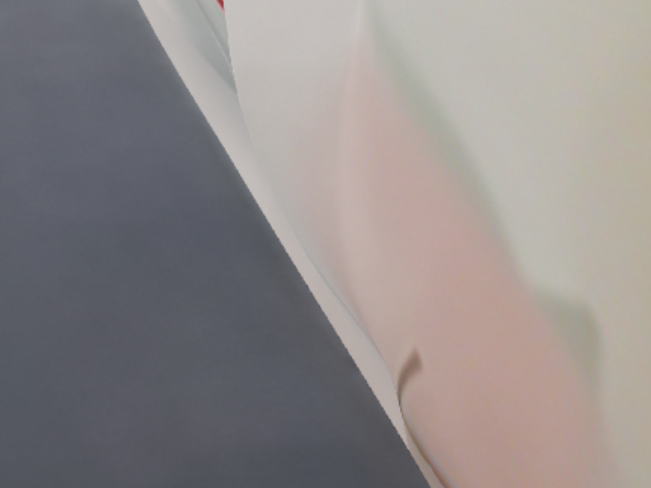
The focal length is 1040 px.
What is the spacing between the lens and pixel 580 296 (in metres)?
0.249

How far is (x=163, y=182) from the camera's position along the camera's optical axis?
0.439 metres

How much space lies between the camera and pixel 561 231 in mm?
244

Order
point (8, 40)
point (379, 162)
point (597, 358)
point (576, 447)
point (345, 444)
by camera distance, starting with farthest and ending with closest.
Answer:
point (8, 40)
point (345, 444)
point (379, 162)
point (576, 447)
point (597, 358)

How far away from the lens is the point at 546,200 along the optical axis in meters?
0.243

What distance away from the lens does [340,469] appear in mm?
334

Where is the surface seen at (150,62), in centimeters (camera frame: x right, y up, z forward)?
(-8.7, 9.0, 51.1)

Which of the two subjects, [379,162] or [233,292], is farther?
[233,292]

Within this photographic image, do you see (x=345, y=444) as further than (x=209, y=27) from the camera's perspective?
No

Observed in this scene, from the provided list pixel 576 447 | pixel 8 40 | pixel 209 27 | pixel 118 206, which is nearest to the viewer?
pixel 576 447

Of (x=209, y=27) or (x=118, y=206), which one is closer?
(x=118, y=206)

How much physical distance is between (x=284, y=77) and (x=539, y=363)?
15.5 centimetres

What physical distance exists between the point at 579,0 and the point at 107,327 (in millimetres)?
221

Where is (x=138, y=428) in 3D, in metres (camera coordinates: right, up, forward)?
(-0.062, -0.061, 0.338)

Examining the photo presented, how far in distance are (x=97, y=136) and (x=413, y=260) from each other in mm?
199

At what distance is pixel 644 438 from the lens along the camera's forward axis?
0.251 meters

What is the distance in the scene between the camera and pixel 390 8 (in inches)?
10.26

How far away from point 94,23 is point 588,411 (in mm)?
363

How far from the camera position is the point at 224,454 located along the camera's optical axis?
334 millimetres

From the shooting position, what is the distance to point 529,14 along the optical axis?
22.1 centimetres

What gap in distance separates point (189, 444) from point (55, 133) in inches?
7.29

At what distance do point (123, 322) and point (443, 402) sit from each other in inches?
4.82

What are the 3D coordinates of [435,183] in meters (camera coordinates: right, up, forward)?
(0.031, 0.017, 0.290)
